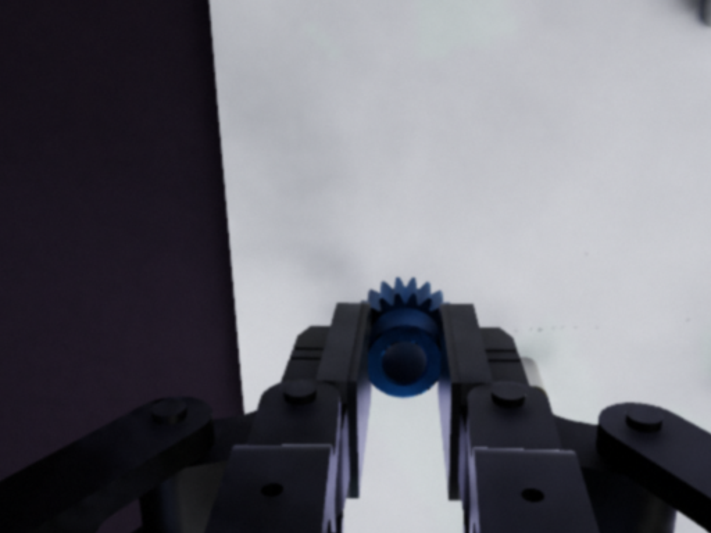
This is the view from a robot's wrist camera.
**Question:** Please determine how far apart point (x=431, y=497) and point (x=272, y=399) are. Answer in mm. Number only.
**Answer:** 118

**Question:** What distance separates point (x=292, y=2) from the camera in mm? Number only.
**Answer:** 176

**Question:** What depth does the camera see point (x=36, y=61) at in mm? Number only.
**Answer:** 191

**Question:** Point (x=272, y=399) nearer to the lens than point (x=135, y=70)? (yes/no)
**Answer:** yes

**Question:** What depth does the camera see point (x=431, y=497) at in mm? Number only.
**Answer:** 218

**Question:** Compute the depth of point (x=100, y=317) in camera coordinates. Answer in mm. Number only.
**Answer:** 214

